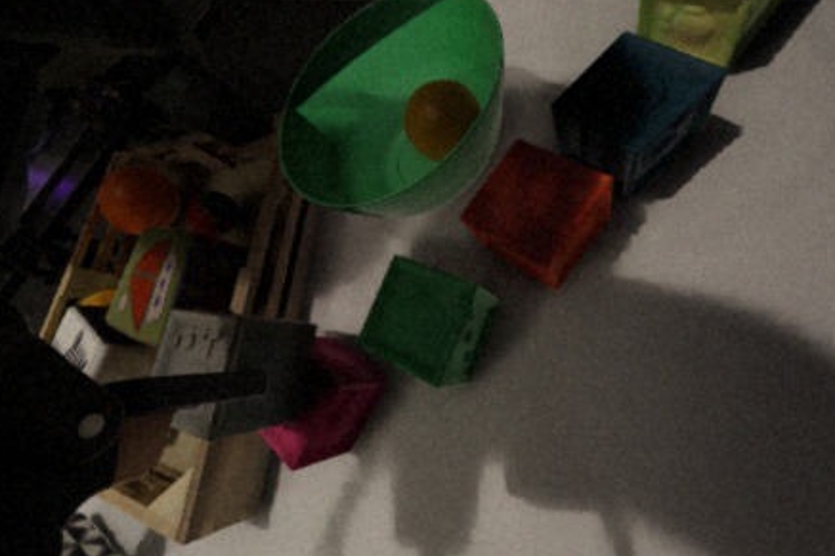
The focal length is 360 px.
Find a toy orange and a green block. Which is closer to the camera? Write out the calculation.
Toy orange: at (144, 203), depth ≈ 36.2 cm
Green block: at (446, 325), depth ≈ 18.4 cm
Comparison: 18.4 < 36.2
Closer to the camera: green block
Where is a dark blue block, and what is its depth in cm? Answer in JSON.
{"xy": [637, 104], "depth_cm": 17.5}
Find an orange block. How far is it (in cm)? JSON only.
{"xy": [558, 213], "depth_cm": 17.7}
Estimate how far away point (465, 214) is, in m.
0.195
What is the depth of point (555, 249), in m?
0.169
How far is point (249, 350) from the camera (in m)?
0.176
